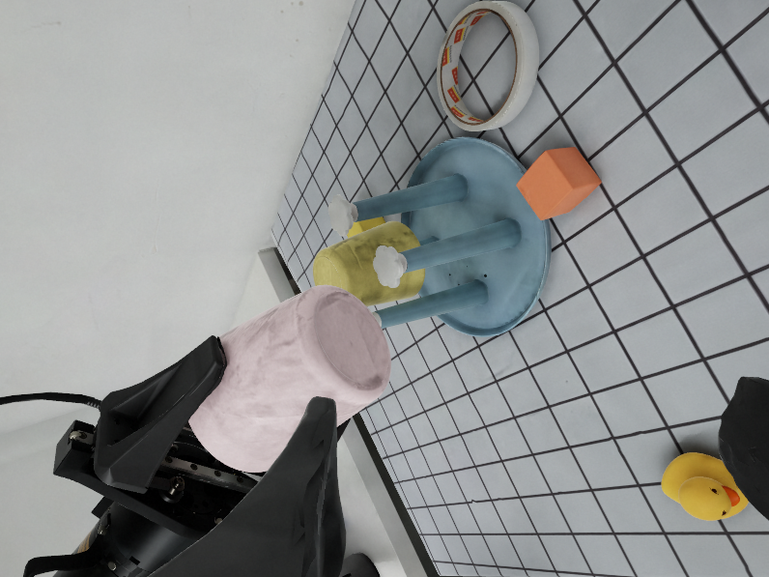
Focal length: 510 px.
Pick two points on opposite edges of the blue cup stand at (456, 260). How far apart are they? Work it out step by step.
Real size ≈ 18.1 cm
Edges: (415, 168), (491, 336)
Size in the image = √((491 − 415)² + (336 − 168)²) = 184 px
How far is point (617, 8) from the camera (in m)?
0.316
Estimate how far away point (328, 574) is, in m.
0.097
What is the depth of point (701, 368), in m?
0.336
